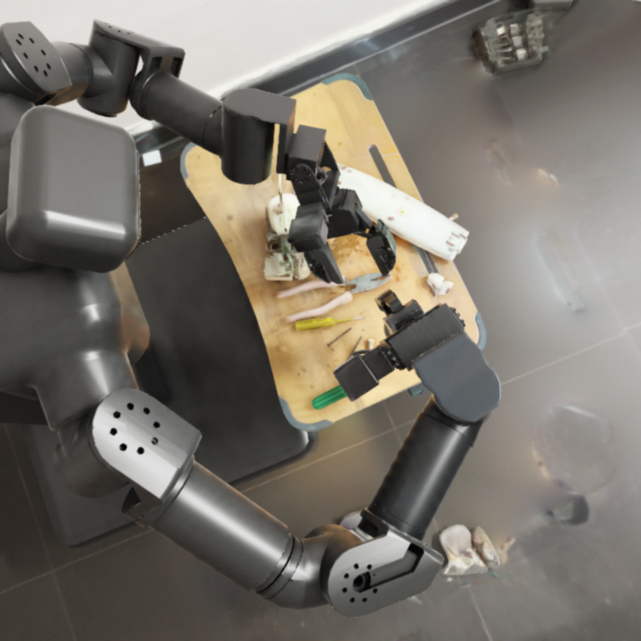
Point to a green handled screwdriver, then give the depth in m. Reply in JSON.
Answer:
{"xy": [324, 398], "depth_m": 1.334}

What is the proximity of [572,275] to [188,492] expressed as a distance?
1314 mm

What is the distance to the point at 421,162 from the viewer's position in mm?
1931

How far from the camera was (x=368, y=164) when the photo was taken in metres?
1.42

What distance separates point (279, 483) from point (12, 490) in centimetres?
67.1

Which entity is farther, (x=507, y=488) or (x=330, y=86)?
(x=507, y=488)

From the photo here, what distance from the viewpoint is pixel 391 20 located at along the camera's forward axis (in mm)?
1900

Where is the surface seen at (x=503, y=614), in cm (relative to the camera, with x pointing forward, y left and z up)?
(174.6, -41.8, -67.1)

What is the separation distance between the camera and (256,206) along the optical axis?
1.43 m

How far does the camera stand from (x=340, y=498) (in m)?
1.82

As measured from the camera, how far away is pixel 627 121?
6.208ft

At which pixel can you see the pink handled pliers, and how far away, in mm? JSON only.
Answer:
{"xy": [366, 286], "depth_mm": 1364}

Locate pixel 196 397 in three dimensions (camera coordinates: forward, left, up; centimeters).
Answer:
(163.0, 26.4, -16.4)

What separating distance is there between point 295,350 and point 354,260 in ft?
0.64

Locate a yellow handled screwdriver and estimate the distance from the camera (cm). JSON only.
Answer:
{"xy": [309, 324], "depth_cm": 136.2}

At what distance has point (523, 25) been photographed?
1.93 meters

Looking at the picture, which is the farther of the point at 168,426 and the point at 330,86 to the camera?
the point at 330,86

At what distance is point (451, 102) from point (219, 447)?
3.421ft

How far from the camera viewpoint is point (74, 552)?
1870mm

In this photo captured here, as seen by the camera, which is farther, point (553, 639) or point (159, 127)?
point (159, 127)
